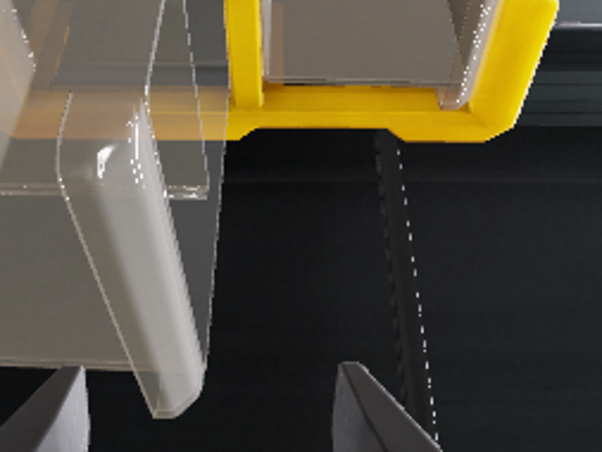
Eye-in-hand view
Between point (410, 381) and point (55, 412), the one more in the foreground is point (55, 412).
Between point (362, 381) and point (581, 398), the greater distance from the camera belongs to point (581, 398).
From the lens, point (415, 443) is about 8 centimeters away.
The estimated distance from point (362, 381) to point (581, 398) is 133 centimeters.
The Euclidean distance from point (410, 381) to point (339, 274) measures 39 centimeters.
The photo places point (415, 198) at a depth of 151 centimeters.
